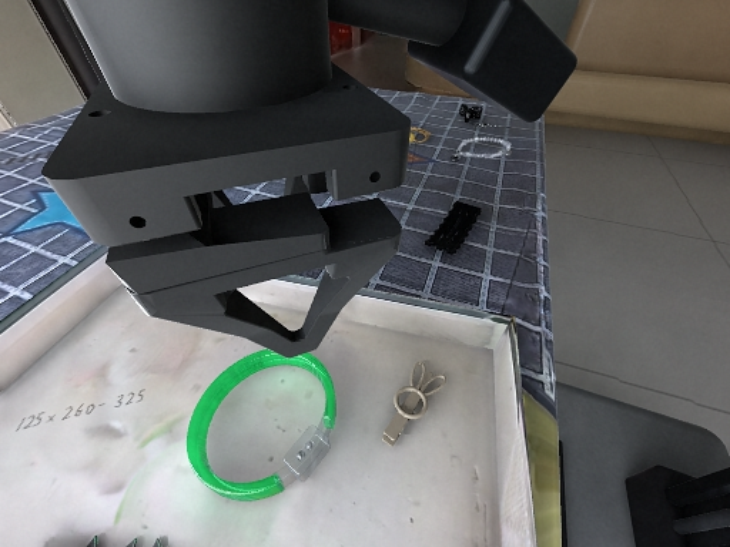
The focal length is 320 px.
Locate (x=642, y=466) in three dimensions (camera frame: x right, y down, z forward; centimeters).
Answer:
(46.2, 32.2, 52.8)

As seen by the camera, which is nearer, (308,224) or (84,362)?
(308,224)

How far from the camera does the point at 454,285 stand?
0.860 feet

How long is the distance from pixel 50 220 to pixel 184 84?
386 mm

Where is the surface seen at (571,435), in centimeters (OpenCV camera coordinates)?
(36.5, 28.7, 56.2)

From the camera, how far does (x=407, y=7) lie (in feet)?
0.286

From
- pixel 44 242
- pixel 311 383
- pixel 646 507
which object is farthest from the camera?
pixel 646 507

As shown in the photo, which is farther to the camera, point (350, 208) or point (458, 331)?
point (458, 331)

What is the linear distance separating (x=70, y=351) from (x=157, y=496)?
0.408ft

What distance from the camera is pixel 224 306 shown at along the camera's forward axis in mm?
83

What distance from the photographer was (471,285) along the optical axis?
263 millimetres

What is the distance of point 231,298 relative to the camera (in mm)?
96

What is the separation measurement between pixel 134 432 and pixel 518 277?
28.6 centimetres

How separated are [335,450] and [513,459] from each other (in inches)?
3.44

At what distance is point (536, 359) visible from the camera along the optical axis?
8.35 inches

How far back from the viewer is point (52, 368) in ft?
0.662

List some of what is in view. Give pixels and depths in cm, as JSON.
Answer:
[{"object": "beige rabbit hair clip", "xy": [409, 406], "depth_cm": 17.8}, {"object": "clear bead strand", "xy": [508, 150], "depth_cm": 43.2}, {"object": "green plastic bangle", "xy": [308, 457], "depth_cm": 15.1}]

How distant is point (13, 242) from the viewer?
0.299 m
